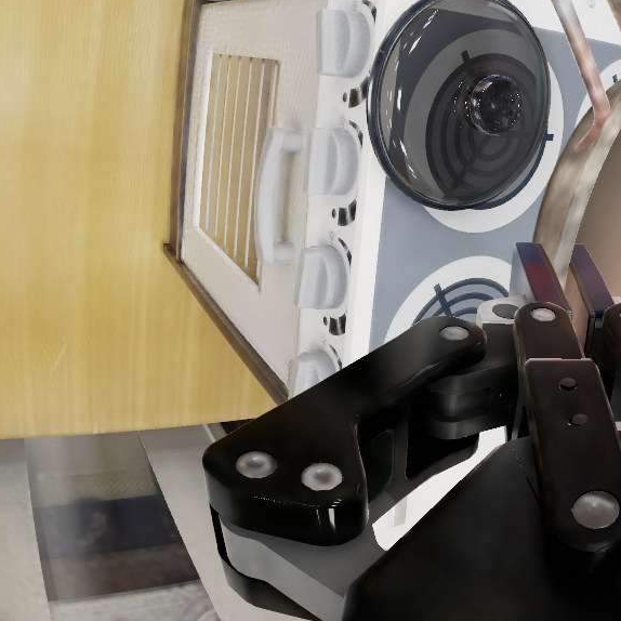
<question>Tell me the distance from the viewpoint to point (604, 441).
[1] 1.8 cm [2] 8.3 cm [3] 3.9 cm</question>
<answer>[2] 8.3 cm</answer>
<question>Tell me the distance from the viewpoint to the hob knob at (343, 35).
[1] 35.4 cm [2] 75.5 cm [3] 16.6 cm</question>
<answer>[1] 35.4 cm</answer>
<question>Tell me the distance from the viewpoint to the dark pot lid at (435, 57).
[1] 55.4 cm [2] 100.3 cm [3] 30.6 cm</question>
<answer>[3] 30.6 cm</answer>
